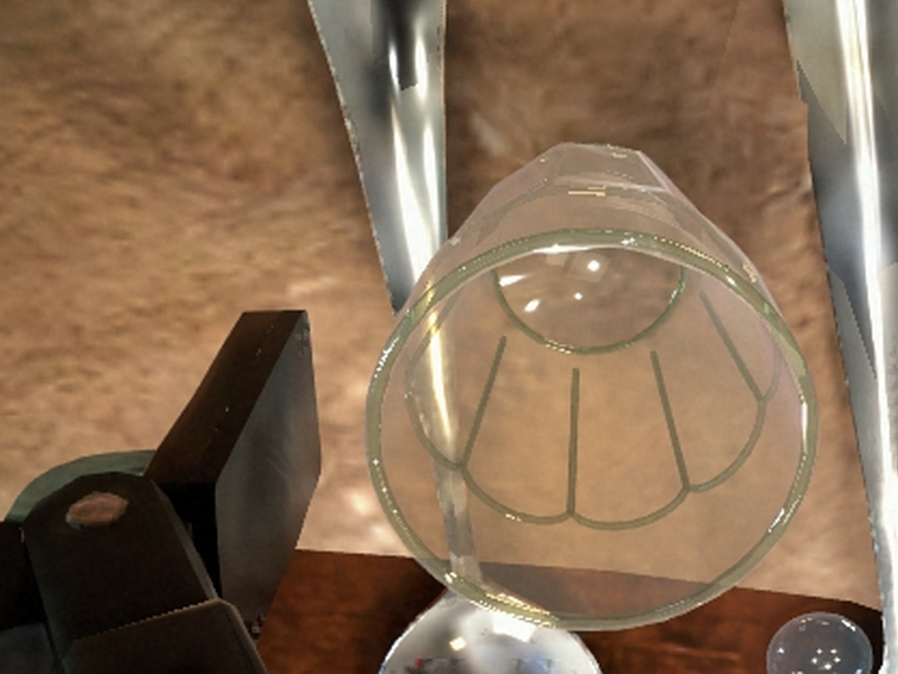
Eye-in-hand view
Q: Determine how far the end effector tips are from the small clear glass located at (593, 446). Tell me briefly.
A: roughly 0.033 meters
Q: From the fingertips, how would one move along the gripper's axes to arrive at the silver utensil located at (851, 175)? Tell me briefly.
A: 0.036 meters right, 0.005 meters up and 0.049 meters forward.
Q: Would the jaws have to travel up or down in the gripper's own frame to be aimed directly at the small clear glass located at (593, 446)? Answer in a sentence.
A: Go down.
